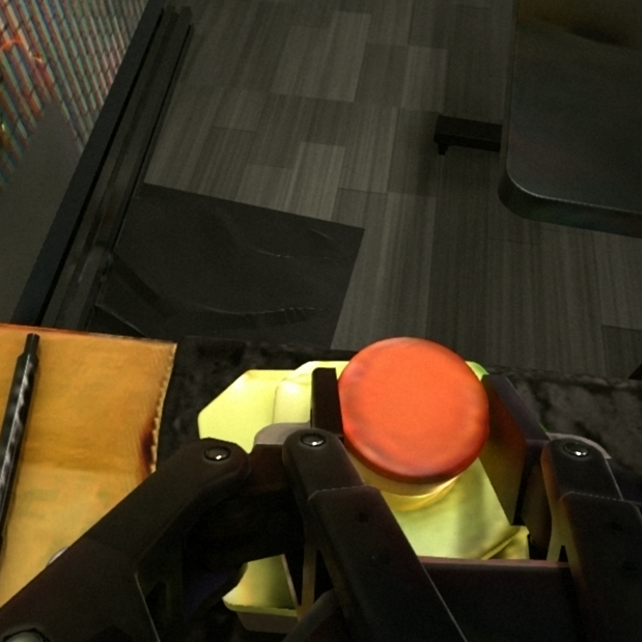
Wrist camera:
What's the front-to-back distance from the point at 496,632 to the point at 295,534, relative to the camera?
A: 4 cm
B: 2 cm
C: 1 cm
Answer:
A
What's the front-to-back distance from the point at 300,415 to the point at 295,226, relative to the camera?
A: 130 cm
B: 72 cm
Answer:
A
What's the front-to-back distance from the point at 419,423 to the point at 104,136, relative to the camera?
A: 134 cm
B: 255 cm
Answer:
A
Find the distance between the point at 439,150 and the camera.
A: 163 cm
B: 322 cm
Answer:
A
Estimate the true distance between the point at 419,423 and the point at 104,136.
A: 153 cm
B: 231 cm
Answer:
A
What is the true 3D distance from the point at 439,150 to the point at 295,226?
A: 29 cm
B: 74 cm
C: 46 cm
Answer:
C
